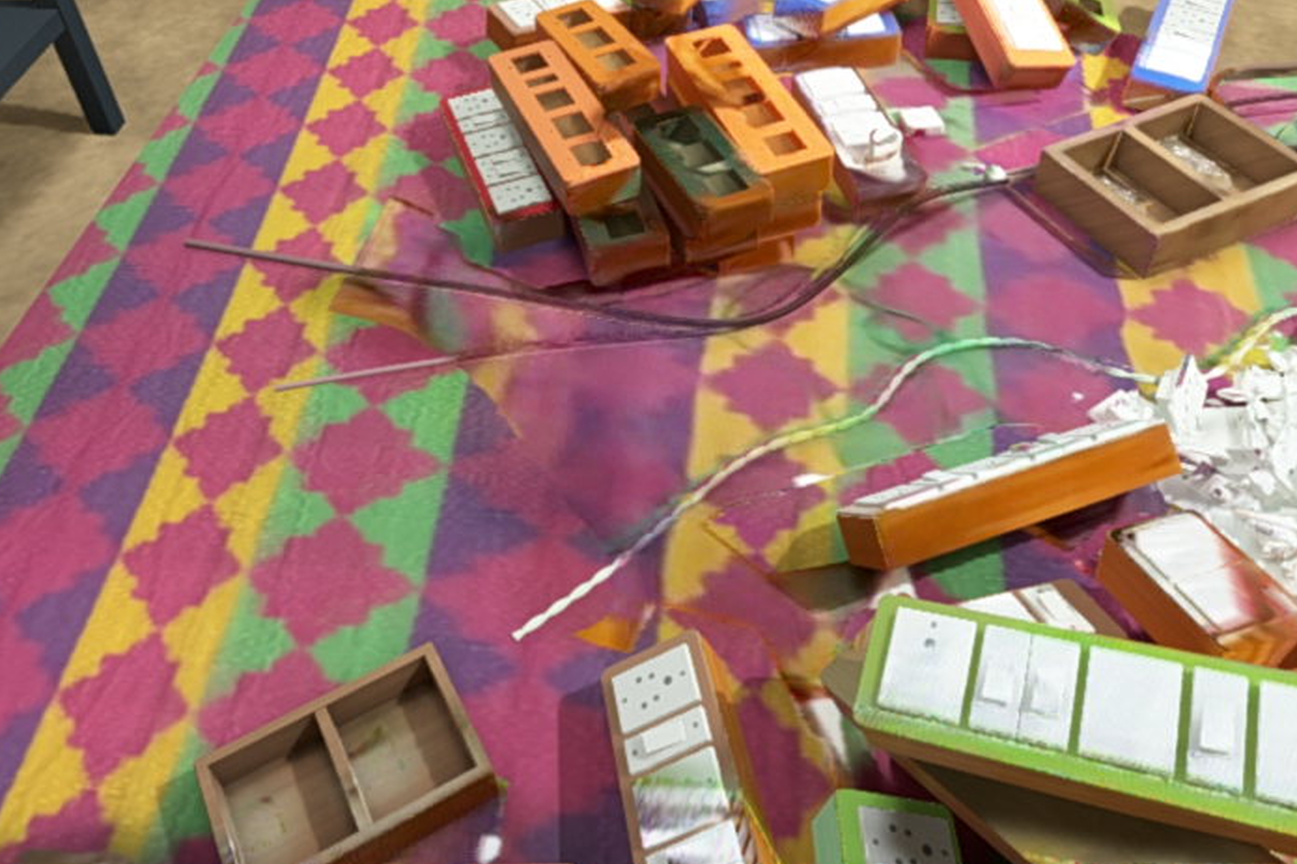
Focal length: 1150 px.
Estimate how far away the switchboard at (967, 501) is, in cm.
84.7
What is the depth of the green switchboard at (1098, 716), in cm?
58.2
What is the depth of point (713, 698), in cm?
72.3
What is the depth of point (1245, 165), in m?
1.16
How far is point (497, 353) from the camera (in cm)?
105.2
